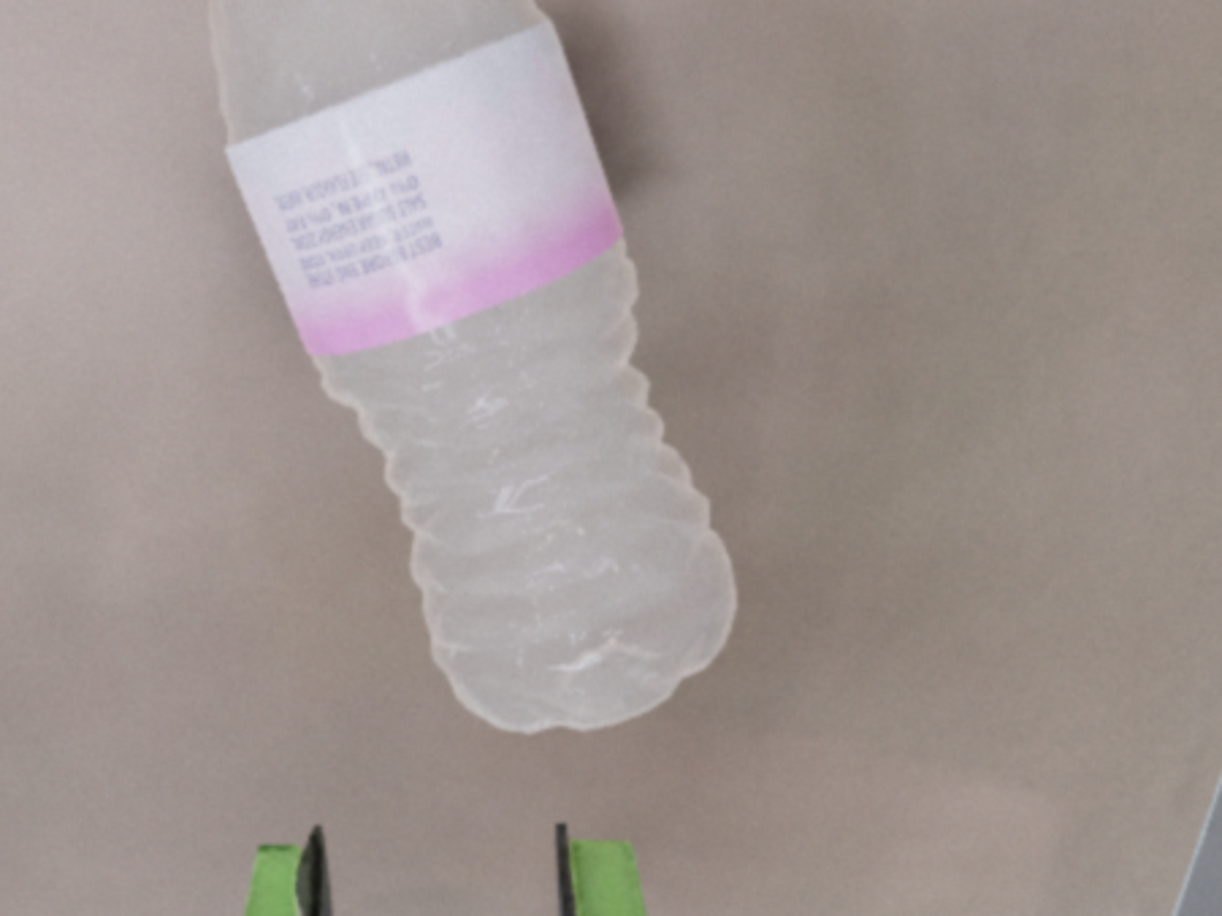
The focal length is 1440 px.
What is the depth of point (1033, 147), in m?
0.27
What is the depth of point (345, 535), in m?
0.29
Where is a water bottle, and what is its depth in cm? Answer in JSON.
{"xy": [486, 272], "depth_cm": 21.5}
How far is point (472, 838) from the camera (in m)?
0.32
